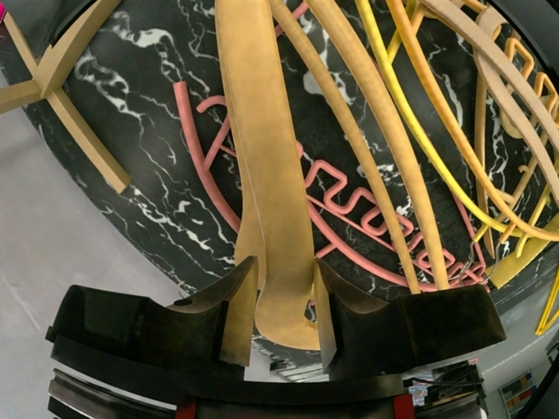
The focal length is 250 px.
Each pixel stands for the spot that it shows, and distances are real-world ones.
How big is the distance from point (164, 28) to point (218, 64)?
5.5 cm

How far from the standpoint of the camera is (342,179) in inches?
7.08

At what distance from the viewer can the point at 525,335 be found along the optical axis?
38.5 cm

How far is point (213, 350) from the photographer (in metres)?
0.065

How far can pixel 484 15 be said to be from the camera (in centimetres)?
8.3

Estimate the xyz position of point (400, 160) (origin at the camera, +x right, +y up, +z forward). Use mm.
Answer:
(55, 22, 103)

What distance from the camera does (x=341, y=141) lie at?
0.604 feet

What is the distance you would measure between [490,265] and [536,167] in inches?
5.62

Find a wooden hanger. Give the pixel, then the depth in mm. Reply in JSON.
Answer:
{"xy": [285, 239], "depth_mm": 126}

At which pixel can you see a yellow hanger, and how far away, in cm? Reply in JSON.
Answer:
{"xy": [367, 21], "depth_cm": 11.2}

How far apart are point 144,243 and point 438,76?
324mm

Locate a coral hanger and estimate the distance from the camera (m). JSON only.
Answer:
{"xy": [235, 221], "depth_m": 0.207}

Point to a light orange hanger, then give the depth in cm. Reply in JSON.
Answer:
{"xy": [410, 39], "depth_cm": 10.4}

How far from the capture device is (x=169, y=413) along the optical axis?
28 millimetres

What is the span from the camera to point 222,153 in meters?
0.195

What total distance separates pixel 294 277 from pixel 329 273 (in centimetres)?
3.2

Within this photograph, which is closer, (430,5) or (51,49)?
(430,5)

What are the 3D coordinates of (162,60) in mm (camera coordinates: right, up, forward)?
(-89, 114, 155)

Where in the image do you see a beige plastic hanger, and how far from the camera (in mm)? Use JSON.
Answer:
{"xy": [452, 15], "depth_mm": 85}

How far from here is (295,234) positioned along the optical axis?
4.88 inches

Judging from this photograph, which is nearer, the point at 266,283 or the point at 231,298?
the point at 231,298
